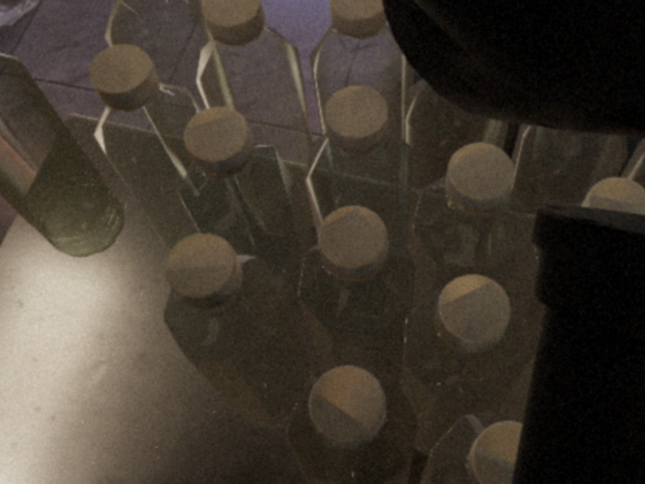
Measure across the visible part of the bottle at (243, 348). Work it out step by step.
Actual span ≈ 5.2 cm
Opposite edges: (202, 373), (294, 318)
Span in pixels = √((294 − 202)² + (373 − 318)²) = 107 px
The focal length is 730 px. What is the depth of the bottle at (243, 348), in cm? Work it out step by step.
Depth = focal length × actual span ÷ span in pixels = 730 × 5.2 ÷ 107 = 35.5 cm
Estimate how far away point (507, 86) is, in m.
0.16
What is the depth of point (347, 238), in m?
0.30
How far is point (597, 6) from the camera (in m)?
0.12
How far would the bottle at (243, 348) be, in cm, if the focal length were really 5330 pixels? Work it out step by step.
Depth = focal length × actual span ÷ span in pixels = 5330 × 5.2 ÷ 107 = 259.0 cm
